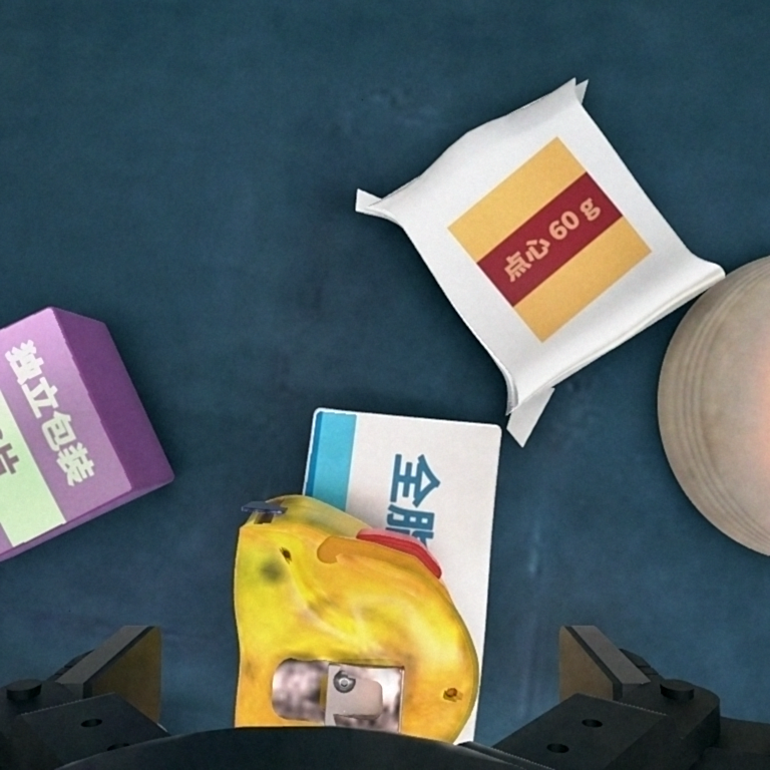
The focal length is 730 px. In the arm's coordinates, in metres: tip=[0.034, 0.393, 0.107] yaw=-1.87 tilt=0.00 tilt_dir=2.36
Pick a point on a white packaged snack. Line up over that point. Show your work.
White packaged snack: at (510, 213)
Spot straight below the gripper: (365, 620)
Offset right in the picture ≈ 0.048 m
Offset up in the picture ≈ 0.125 m
Picture right, in the arm's axes = (cos(yaw), sin(yaw)) = (cos(-1.87), sin(-1.87)) = (-0.295, -0.956)
Picture up, in the arm's axes = (-sin(yaw), cos(yaw)) = (0.956, -0.295)
Move = offset right × picture right + offset up × picture up = 0.048 × (-0.295, -0.956) + 0.125 × (0.956, -0.295) = (0.105, -0.083) m
Goal = tip + move = (0.034, 0.393) + (0.105, -0.083) = (0.139, 0.310) m
Length of the move = √(0.105² + (-0.083)²) = 0.134 m
Lined up before the move (within 0.02 m)? 0.134 ≥ 0.02, so no
